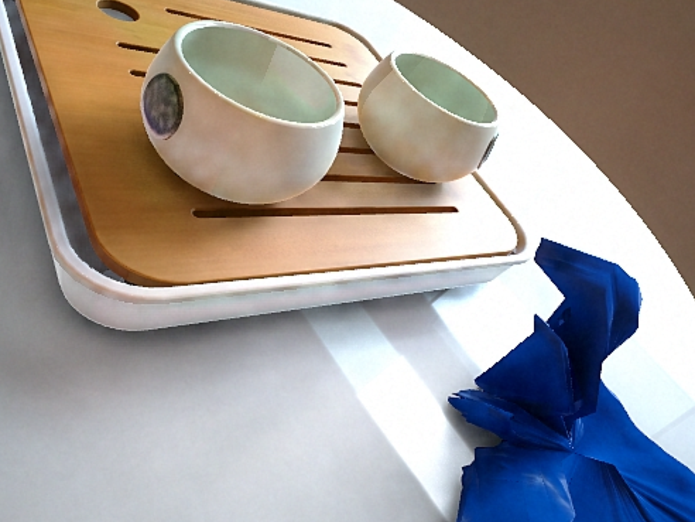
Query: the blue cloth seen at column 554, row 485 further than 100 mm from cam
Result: yes
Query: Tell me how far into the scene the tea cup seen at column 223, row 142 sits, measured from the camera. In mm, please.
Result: 170 mm
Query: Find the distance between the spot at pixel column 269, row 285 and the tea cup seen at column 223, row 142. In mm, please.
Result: 44 mm
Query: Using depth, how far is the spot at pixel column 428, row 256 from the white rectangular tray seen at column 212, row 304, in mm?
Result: 90 mm
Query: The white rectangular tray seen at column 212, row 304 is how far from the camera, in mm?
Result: 179 mm
